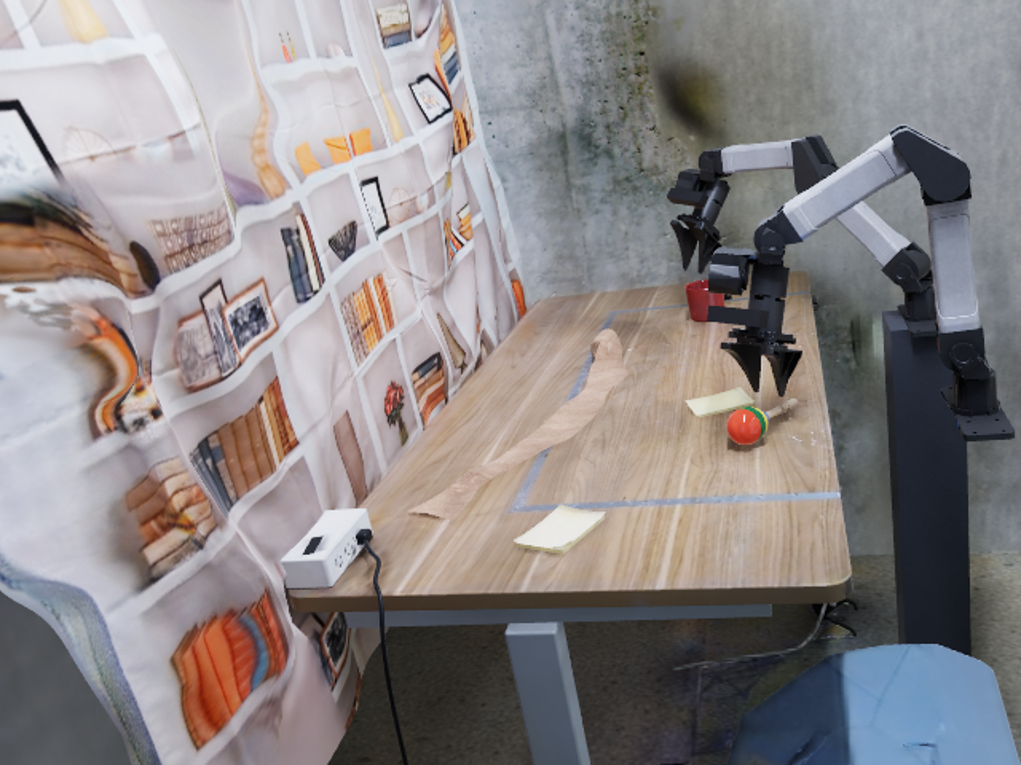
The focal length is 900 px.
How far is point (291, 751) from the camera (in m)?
1.121
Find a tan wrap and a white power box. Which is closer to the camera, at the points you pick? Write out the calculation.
Tan wrap: at (603, 365), depth ≈ 186.0 cm
White power box: at (337, 534), depth ≈ 124.1 cm
Depths: 124.1 < 186.0
Closer: white power box
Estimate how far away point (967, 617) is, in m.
2.011
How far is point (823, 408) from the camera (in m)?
1.498
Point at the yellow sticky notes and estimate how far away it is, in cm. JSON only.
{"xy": [559, 531], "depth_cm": 122.9}
